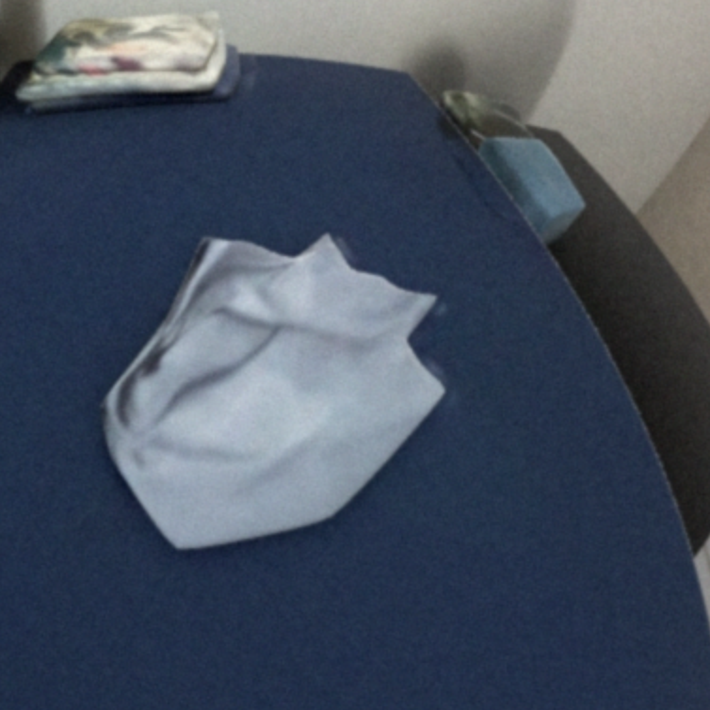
**Along the viewing direction, how far away is point x=78, y=588?
(A) 0.284m
(B) 0.197m**
(B) 0.197m

**Tell me the distance between the camera and the crumpled cloth @ x=257, y=428.
(A) 0.139m
(B) 0.077m
(C) 0.251m**
(C) 0.251m

**Which is closest to the camera between point x=234, y=439 and the folded cream cloth @ x=193, y=80?
(A) the folded cream cloth @ x=193, y=80
(B) point x=234, y=439**
(B) point x=234, y=439

